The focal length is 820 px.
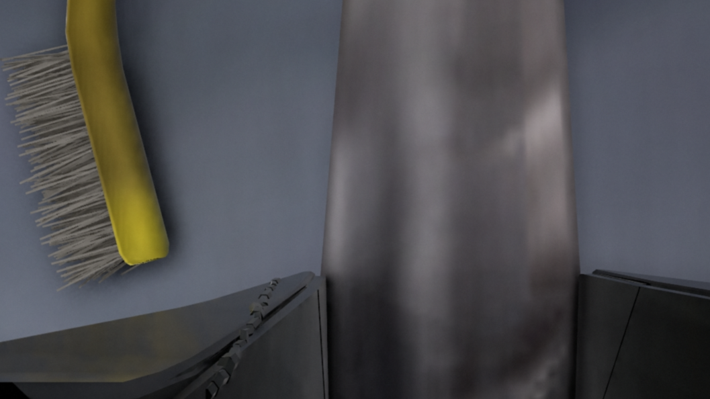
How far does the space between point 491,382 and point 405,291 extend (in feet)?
0.04

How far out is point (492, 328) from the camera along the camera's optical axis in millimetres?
80

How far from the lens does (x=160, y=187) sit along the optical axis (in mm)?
166

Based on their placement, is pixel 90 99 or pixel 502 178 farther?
pixel 90 99

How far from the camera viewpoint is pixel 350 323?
84 millimetres

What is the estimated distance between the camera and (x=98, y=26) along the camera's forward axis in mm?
155

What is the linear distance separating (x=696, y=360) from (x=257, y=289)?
0.108 ft

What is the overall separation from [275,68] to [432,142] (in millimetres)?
84

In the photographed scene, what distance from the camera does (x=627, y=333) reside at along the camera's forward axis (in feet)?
0.24

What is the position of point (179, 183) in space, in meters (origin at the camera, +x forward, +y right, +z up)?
(0.165, -0.035, 0.003)

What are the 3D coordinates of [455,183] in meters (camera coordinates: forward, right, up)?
(0.080, 0.010, 0.002)

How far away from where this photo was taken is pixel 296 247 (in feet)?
0.50

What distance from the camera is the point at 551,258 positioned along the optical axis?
3.26 inches

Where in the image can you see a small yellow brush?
[109, 198]

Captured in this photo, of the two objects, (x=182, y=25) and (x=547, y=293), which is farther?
(x=182, y=25)

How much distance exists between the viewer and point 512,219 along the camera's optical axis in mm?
80

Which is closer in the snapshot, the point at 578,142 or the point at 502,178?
the point at 502,178
